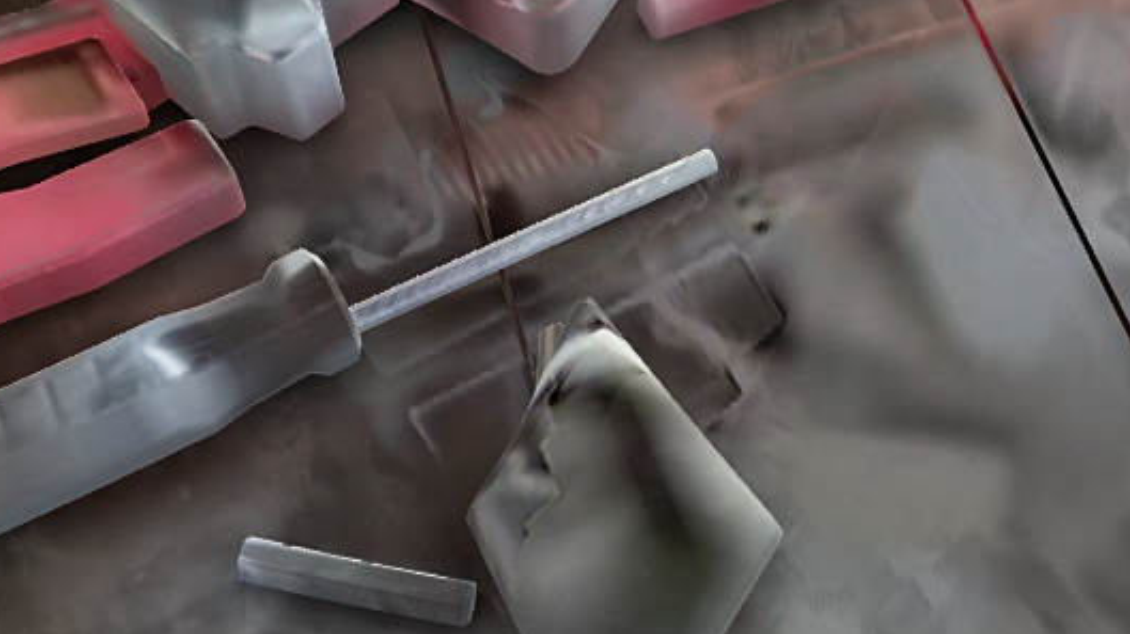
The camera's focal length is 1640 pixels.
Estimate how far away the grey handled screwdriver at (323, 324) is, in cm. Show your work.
Real span: about 3.2 cm
Endpoints: (291, 254), (343, 367)
Apparent span = sqrt((343 - 291)^2 + (367 - 254)^2) = 124 px
Depth = focal length * real span / apparent span = 1640 * 3.2 / 124 = 42.3 cm
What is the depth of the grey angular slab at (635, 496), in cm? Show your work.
Real span: about 6.6 cm
Endpoints: (506, 604), (706, 438)
Apparent span = sqrt((706 - 506)^2 + (604 - 438)^2) = 260 px
Depth = focal length * real span / apparent span = 1640 * 6.6 / 260 = 41.6 cm
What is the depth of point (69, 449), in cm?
40.5
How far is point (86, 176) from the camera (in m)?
0.455
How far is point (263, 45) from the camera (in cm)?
45.1
